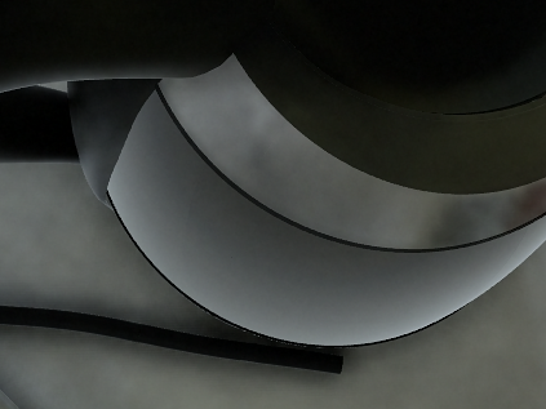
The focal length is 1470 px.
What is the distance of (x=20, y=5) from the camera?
1.082ft

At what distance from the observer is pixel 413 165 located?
0.332 m

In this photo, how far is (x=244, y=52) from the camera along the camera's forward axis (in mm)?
329

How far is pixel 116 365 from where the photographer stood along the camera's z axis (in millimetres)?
516

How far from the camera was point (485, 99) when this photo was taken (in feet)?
1.061

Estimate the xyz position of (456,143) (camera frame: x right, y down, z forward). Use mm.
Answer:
(41, -14, 327)

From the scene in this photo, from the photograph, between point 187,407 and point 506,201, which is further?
point 187,407

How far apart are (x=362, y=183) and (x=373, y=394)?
7.89 inches

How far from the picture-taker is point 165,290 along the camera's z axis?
20.64 inches

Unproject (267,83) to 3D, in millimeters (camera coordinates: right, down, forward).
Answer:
(-1, -27, 329)

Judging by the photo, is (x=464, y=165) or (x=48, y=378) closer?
(x=464, y=165)

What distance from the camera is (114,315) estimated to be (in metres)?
0.520

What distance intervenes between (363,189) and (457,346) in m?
0.205

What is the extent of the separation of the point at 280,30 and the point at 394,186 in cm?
4.6

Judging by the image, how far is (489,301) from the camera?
539mm

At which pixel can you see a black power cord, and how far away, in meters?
[165,336], 0.513 meters

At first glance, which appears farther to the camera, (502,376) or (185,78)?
(502,376)

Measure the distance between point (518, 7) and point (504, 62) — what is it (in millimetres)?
13
